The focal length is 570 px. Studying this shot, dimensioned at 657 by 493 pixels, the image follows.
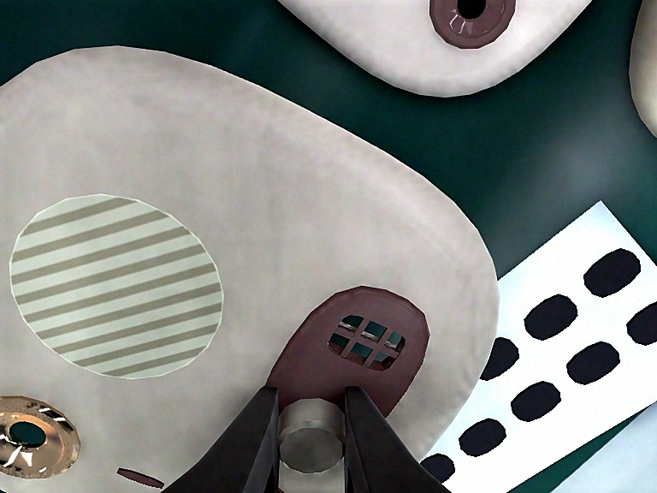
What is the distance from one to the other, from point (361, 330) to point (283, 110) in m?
0.040

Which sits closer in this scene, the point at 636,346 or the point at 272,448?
the point at 272,448

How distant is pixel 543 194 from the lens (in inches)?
6.70

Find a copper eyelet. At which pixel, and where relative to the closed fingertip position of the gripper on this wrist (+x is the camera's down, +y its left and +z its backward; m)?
(54, 424), offset (0.002, 0.049, 0.003)

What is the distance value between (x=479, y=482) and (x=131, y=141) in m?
0.181

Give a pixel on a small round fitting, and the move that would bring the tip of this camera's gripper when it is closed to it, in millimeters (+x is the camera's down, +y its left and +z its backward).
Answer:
[491, 25], offset (-87, -44, -30)

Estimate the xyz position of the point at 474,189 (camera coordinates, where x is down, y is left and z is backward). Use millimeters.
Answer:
(-17, -43, -169)

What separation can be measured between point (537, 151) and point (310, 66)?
70 mm

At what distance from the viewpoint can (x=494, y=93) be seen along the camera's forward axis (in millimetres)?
159

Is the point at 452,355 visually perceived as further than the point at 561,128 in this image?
No

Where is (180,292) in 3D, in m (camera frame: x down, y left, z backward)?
(0.008, 0.025, -0.098)

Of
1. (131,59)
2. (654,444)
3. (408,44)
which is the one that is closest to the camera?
(131,59)

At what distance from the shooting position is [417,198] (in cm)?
9.4

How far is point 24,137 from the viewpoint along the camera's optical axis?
0.087 metres

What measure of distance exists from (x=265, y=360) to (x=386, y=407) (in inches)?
0.99

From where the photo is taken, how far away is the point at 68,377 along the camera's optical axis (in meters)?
0.106

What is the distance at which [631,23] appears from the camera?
0.152 m

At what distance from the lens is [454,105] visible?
0.525 ft

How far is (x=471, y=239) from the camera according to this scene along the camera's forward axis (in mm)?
99
